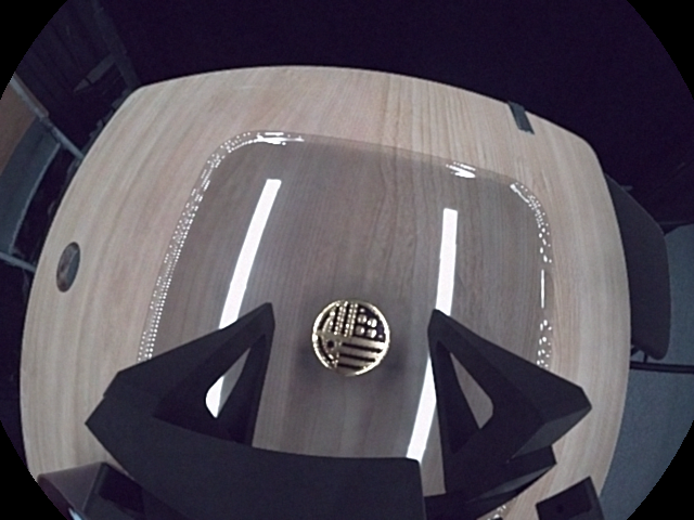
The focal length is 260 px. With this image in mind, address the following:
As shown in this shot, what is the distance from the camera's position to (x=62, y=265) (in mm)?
154

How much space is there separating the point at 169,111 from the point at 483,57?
1019mm

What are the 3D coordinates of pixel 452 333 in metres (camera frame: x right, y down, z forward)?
(0.038, 0.026, 0.087)

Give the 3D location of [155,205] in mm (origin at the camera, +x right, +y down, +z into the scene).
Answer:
(-148, -42, 163)

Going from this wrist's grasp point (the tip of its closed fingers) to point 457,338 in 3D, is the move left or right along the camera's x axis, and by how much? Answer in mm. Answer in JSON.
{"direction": "right", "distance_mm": 36}

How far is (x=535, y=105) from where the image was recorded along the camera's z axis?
891mm

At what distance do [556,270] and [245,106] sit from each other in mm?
283

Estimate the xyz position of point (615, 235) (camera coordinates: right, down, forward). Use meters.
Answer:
(0.254, -0.023, 0.156)

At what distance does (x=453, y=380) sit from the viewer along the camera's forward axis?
0.305ft

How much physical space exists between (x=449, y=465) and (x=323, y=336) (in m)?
0.07

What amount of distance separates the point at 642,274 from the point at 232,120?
0.78 meters

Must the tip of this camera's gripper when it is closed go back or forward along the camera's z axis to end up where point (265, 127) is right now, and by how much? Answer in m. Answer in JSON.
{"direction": "forward", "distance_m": 0.068}

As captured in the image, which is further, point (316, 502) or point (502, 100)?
point (502, 100)

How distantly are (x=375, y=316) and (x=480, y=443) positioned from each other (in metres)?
0.07

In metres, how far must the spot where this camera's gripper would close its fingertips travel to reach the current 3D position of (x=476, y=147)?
0.16

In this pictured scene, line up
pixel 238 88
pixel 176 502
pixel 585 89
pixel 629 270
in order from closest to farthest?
pixel 176 502 → pixel 238 88 → pixel 629 270 → pixel 585 89

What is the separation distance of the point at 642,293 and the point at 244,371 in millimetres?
709

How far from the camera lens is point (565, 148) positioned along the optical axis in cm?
18.6

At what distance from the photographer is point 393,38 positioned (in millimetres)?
784

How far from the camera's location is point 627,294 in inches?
5.43

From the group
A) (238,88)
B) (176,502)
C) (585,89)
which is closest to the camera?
(176,502)

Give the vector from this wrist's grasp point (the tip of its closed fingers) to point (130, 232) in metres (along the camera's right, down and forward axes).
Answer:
(-0.171, -0.047, 0.040)

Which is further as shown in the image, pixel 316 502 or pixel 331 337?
pixel 331 337

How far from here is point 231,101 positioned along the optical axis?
19.8 cm

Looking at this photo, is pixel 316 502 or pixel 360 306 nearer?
pixel 316 502

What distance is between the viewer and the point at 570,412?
35 millimetres

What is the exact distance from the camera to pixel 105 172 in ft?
0.59
